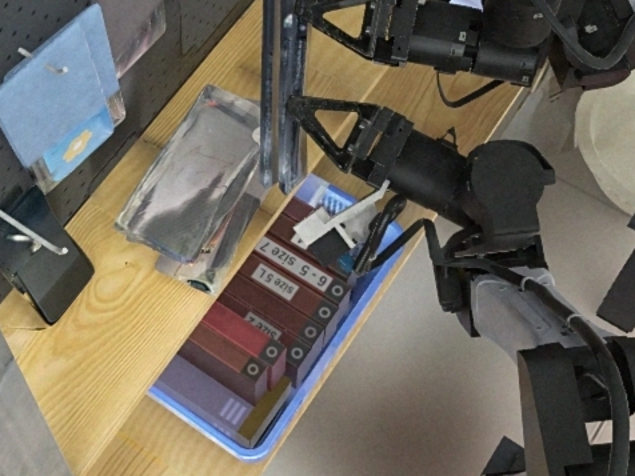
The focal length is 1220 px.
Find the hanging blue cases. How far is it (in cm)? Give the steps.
Pixel: (47, 140)
Edge pixels: (10, 146), (113, 62)
Span in pixels = sqrt((113 - 10)**2 + (146 - 62)**2) = 133 px
Actual span ~ 12.5 cm
Distance = focal length * actual span / span in pixels = 1220 * 12.5 / 133 = 114.7 cm
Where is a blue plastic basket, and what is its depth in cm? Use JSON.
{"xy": [271, 438], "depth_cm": 134.9}
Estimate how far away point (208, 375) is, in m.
1.455
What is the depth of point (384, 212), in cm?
102.5
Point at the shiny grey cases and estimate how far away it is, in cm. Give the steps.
Pixel: (207, 159)
Edge pixels: (158, 271), (246, 98)
Span in pixels = sqrt((246 - 158)**2 + (271 - 98)**2) = 194 px
Actual span ~ 20.2 cm
Distance = focal length * actual span / span in pixels = 1220 * 20.2 / 194 = 127.0 cm
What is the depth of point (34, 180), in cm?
115.4
